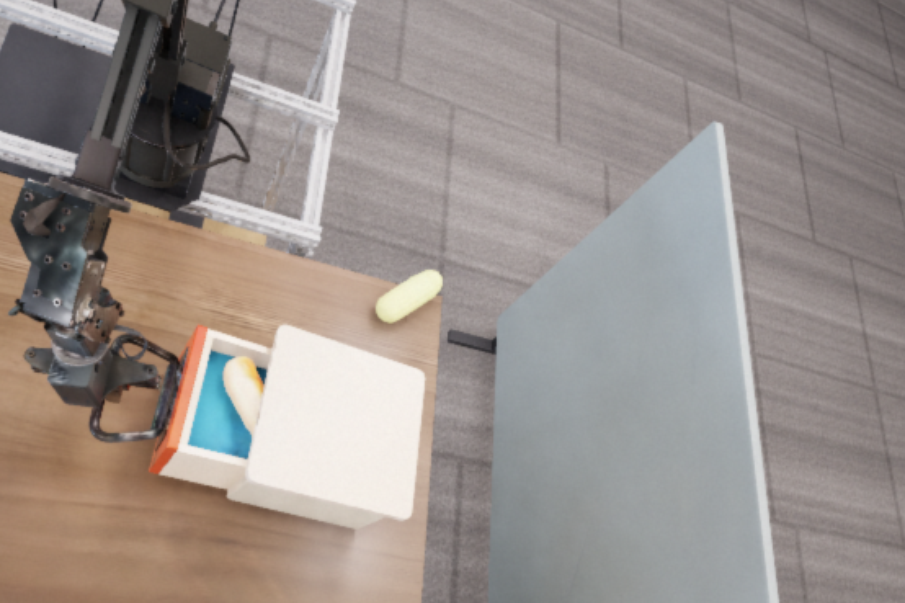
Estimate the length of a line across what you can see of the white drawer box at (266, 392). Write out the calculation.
Actual size ≈ 17.1 cm
Edges: (241, 502), (283, 325)
Size in the image = √((283 − 241)² + (502 − 325)²) = 182 px
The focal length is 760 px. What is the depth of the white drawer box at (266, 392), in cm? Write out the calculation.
Depth = focal length × actual size ÷ size in the image = 760 × 17.1 ÷ 182 = 71.4 cm
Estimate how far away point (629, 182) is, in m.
2.246
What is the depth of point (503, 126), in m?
2.109
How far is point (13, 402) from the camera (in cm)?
68.3
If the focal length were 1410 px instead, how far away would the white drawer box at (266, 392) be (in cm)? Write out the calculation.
Depth = focal length × actual size ÷ size in the image = 1410 × 17.1 ÷ 182 = 132.5 cm
